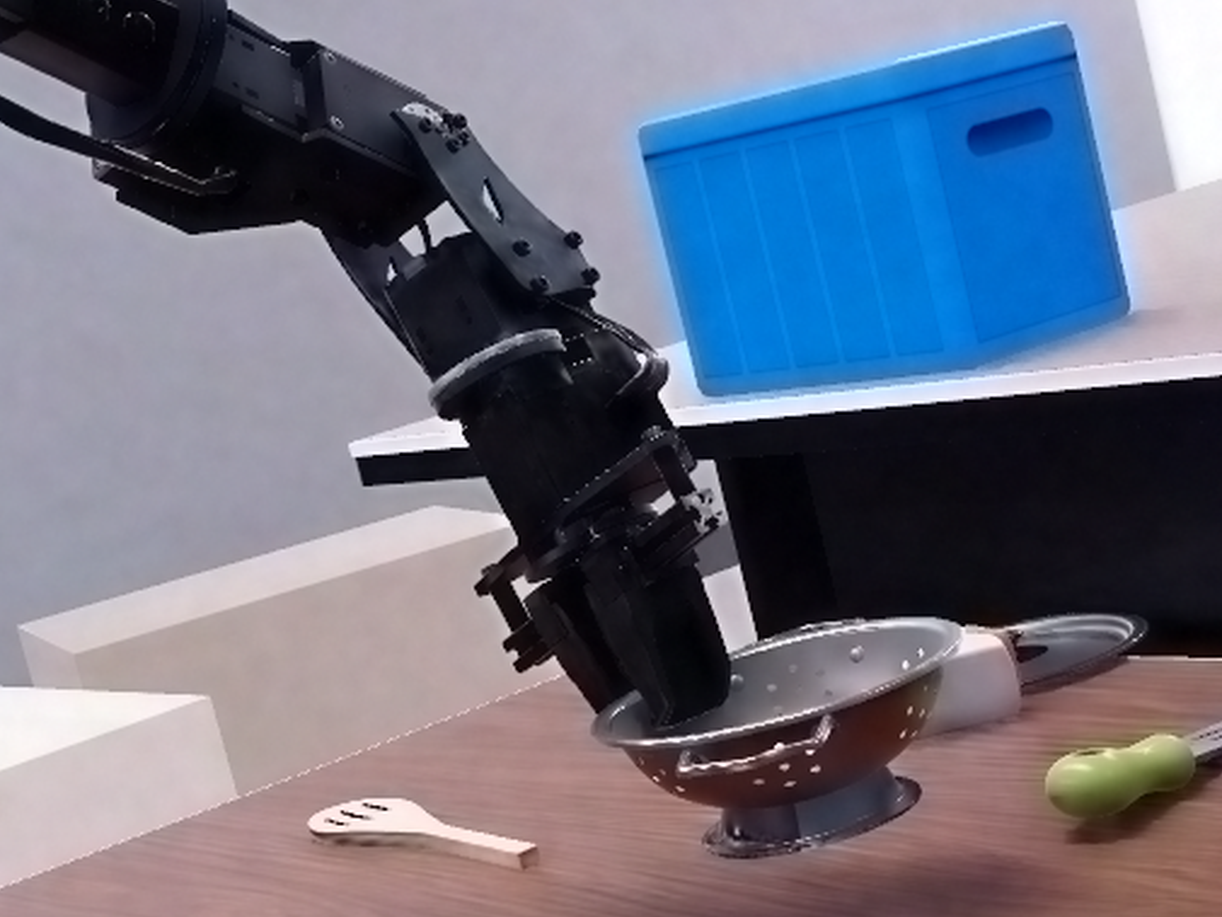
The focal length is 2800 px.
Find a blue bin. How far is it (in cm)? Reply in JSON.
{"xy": [821, 177], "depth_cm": 101.7}
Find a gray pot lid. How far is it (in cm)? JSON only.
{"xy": [1039, 639], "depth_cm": 97.9}
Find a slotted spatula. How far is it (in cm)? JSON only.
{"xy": [1078, 794], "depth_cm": 72.8}
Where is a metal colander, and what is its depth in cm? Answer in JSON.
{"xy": [734, 746], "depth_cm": 67.2}
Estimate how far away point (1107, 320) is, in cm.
103.1
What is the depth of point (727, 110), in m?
1.049
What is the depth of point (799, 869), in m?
0.770
